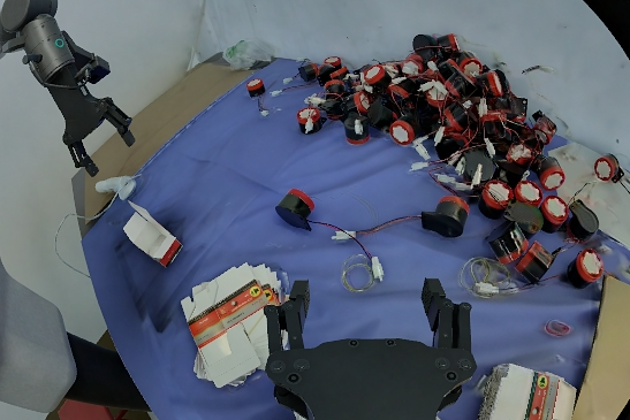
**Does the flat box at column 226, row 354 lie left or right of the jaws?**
Left.

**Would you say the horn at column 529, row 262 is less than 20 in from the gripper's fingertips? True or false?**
True.

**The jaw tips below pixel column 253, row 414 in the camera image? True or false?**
False.

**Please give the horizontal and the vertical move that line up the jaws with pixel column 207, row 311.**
8.7 in to the left; 7.0 in down.

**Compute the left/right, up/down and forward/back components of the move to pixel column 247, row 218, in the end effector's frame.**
7.8 in to the left; 4.0 in down; 11.9 in forward.

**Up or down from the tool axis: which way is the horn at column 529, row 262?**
Down.

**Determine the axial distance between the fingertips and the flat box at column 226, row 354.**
3.0 in.

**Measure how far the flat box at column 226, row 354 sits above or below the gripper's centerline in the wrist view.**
8.2 in down.

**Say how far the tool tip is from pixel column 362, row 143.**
17.4 in.

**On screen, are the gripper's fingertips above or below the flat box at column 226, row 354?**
Above.

